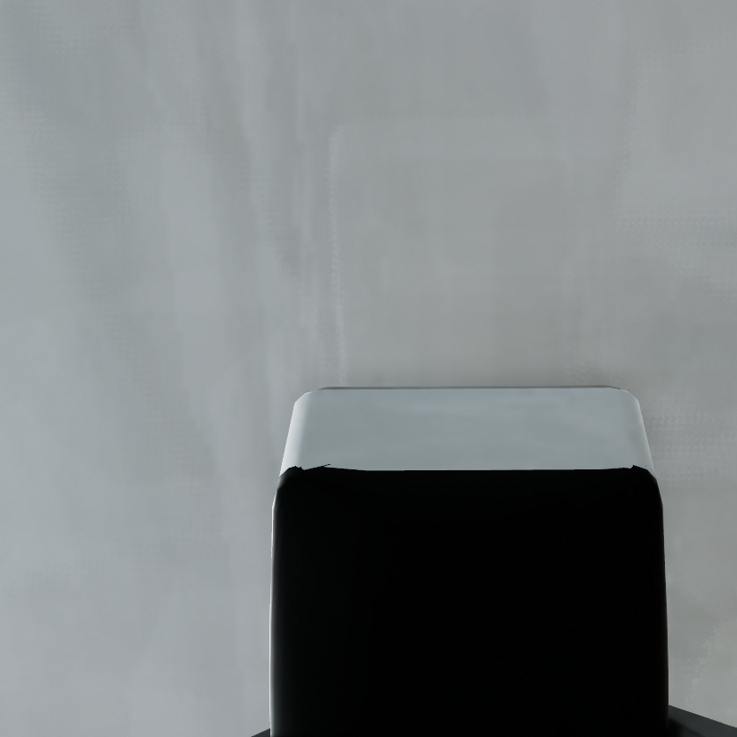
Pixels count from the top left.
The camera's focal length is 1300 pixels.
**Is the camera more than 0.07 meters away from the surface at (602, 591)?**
Yes

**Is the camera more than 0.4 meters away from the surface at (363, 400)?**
No

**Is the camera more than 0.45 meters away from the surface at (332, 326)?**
No

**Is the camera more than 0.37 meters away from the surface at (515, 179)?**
No

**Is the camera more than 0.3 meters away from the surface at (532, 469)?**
No

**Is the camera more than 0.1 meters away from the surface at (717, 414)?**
Yes

